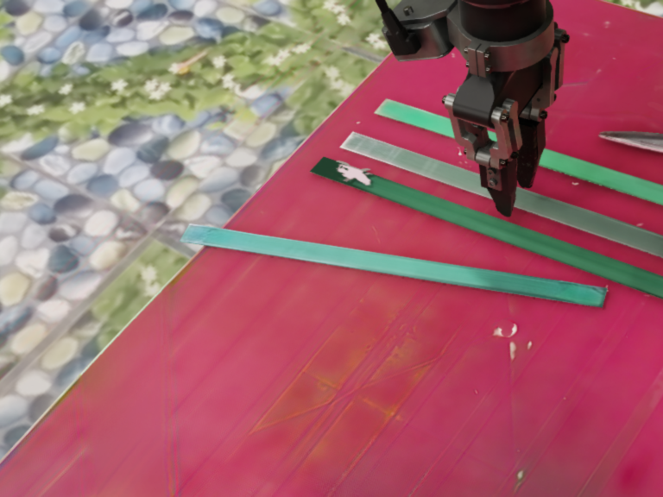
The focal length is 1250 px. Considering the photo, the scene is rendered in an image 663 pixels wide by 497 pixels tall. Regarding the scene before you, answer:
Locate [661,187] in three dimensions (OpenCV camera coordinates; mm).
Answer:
(220, -41, 832)

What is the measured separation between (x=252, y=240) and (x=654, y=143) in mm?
284

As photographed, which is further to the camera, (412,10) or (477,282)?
(477,282)

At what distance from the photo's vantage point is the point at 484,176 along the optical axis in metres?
0.789

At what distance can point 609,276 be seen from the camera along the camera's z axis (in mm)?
789

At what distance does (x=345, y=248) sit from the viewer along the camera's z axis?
2.757ft

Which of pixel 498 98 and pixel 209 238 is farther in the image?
pixel 209 238

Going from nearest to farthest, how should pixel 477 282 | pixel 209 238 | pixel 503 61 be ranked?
pixel 503 61 → pixel 477 282 → pixel 209 238

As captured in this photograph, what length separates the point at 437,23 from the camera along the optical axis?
2.403 feet

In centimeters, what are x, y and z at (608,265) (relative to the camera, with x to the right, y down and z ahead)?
(17.6, 1.1, 79.5)

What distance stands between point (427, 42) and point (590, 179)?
0.584 ft

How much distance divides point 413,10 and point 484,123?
0.275 ft

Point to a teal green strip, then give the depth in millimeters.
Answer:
[404,265], 822 millimeters

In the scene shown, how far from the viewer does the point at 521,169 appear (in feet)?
2.702

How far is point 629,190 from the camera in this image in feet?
2.739

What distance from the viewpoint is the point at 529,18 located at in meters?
0.694

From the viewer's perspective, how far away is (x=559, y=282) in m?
0.792
